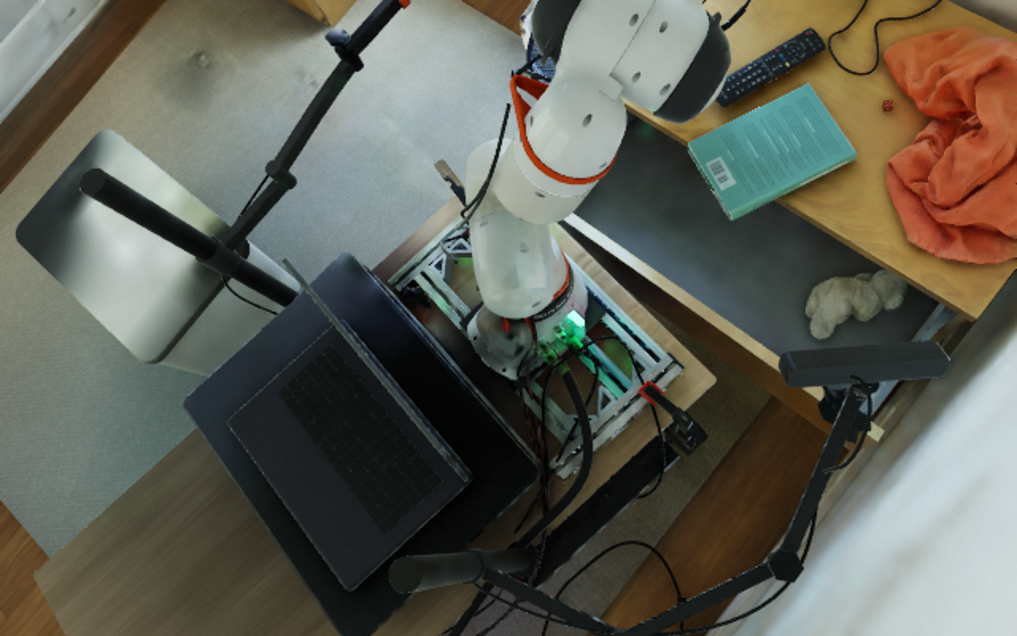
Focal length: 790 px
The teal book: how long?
Roughly 0.24 m.

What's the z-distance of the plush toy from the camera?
That's 1.47 m.

